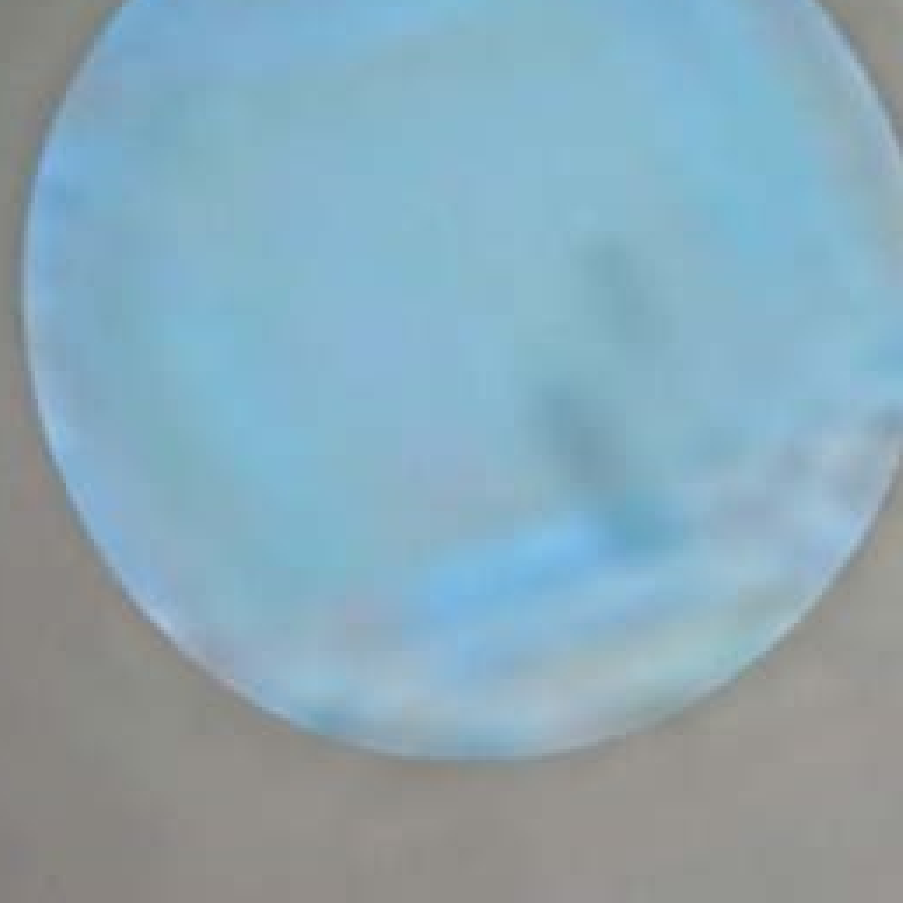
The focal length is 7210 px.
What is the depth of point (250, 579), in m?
0.599
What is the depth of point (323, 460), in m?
0.601
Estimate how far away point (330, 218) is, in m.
0.603
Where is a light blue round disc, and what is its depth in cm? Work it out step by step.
Location: (495, 299)
Edges: (70, 500), (878, 96)
Apparent size = √((878 - 70)² + (500 - 96)²) = 903 px
True size ≈ 7.6 cm
Distance = focal length · true size / apparent size = 7210 · 7.6 / 903 = 60.7 cm
